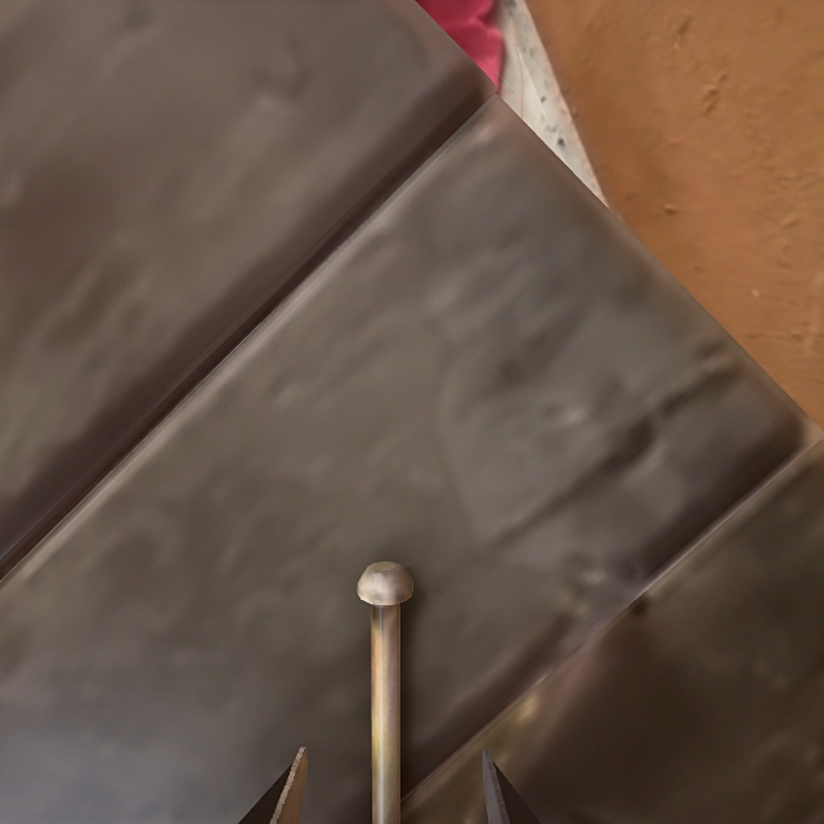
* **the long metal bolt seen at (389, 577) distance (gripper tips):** 27 millimetres.
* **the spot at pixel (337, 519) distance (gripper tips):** 38 millimetres.
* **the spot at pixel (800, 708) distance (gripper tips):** 75 millimetres.
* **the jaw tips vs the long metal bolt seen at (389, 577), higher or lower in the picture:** Lower.
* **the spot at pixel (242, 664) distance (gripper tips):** 33 millimetres.
